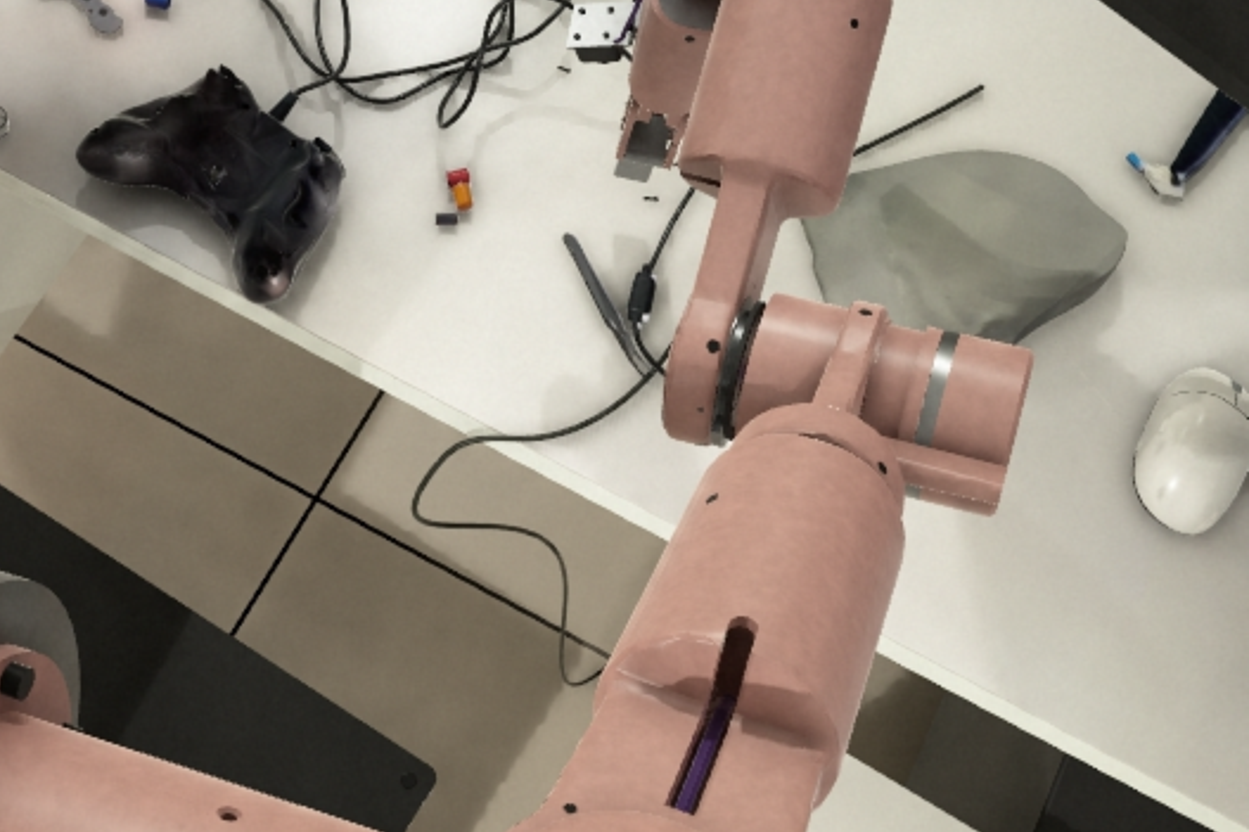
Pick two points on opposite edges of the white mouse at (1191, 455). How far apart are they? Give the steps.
Real size ≈ 9.7 cm
Edge pixels: (1158, 522), (1230, 379)
Apparent size = sqrt((1230 - 1158)^2 + (522 - 379)^2) = 160 px
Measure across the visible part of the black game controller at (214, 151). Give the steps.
Real size ≈ 13.6 cm
Edge pixels: (149, 100), (322, 237)
Apparent size = sqrt((322 - 149)^2 + (237 - 100)^2) = 221 px
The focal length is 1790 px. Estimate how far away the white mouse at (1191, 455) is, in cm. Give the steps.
Depth = focal length * real size / apparent size = 1790 * 9.7 / 160 = 108.5 cm
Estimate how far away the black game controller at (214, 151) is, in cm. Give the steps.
Depth = focal length * real size / apparent size = 1790 * 13.6 / 221 = 110.2 cm
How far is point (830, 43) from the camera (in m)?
0.696
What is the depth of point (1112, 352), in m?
1.095
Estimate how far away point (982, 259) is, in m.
1.108
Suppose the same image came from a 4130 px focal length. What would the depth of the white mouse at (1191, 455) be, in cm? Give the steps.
Depth = focal length * real size / apparent size = 4130 * 9.7 / 160 = 250.4 cm
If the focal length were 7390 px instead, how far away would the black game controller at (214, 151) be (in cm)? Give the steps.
Depth = focal length * real size / apparent size = 7390 * 13.6 / 221 = 454.8 cm
